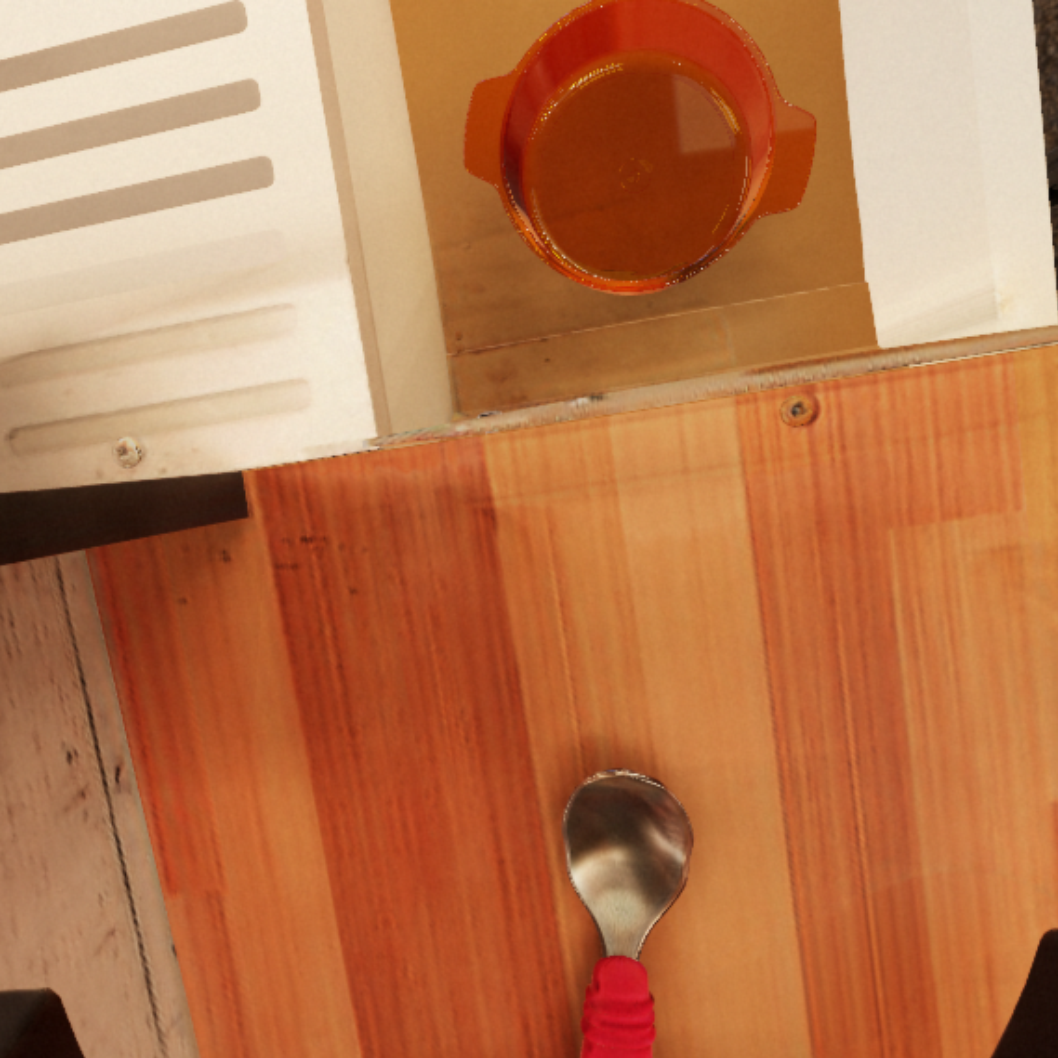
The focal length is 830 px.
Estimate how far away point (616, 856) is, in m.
0.208
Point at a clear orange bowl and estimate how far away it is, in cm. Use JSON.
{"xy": [620, 170], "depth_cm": 28.6}
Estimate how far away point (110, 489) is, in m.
0.163
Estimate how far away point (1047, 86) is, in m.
0.639
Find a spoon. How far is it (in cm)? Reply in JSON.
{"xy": [625, 846], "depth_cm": 20.7}
